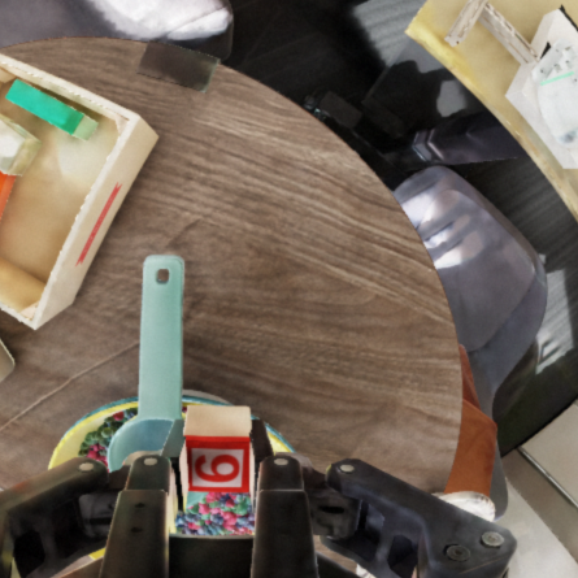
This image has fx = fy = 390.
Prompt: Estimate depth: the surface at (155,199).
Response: 23.7 centimetres

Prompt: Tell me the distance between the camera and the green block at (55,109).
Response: 18.1 centimetres

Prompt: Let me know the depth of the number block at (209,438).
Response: 12.5 centimetres

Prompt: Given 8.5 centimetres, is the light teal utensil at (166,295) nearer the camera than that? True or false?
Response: false

